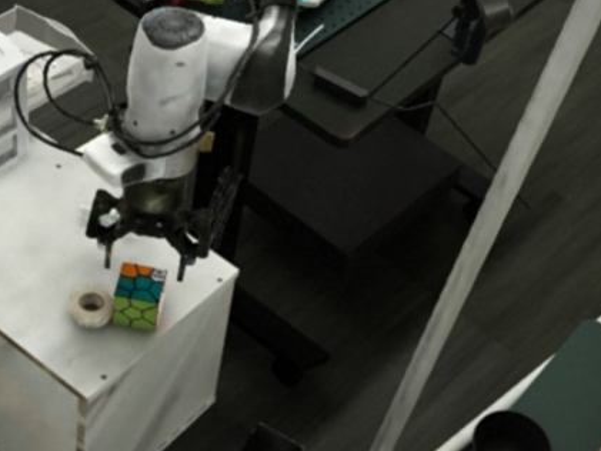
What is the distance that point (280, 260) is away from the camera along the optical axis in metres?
2.715

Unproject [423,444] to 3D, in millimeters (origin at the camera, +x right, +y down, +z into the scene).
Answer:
(252, 450, 2430)

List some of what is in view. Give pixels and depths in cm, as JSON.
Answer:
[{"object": "black bowl", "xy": [518, 446], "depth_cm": 223.7}, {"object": "puzzle cube", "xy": [139, 306], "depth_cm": 147.3}]

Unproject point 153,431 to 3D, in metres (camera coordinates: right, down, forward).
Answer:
(-0.211, 0.297, 1.684)

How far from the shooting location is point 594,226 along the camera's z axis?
2958mm

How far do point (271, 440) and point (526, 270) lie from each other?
3.305 feet

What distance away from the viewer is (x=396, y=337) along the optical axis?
8.574ft

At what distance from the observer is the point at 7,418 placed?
1.729 m

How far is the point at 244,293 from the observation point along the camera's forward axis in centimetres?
251.4

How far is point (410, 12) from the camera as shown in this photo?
7.086 feet

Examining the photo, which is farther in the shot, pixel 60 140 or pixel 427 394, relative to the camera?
pixel 60 140

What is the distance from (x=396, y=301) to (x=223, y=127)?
0.714 m

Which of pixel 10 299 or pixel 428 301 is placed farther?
pixel 428 301

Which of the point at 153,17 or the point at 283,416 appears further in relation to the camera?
the point at 283,416

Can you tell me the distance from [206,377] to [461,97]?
1.686 m

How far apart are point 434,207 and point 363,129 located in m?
1.026

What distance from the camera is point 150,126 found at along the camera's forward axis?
1317mm

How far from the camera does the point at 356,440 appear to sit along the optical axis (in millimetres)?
2411
